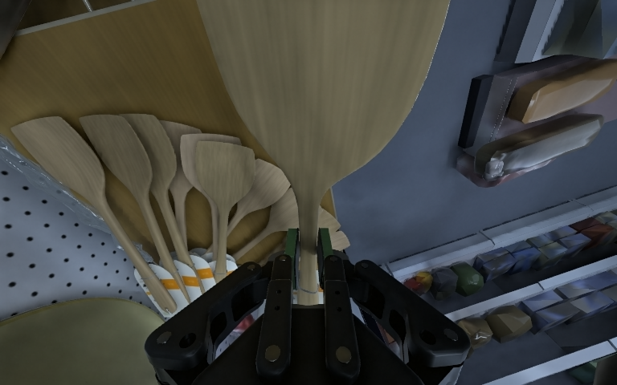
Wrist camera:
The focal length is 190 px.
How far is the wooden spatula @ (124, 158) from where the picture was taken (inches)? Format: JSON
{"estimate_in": 10.3}
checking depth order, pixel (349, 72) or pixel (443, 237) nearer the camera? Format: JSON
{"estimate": "pixel (349, 72)"}
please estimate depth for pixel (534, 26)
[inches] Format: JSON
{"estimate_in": 28.8}
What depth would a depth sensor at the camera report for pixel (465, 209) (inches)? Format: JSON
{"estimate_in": 60.4}
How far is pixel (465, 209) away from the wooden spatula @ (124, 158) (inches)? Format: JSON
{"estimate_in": 77.4}
